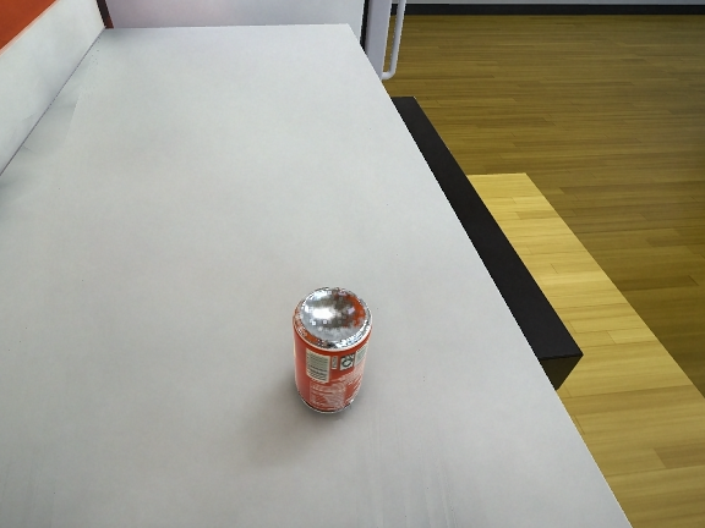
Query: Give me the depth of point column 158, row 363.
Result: 359 millimetres
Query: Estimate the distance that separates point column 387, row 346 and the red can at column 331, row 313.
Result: 117 millimetres
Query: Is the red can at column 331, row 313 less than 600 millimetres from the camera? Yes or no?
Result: Yes
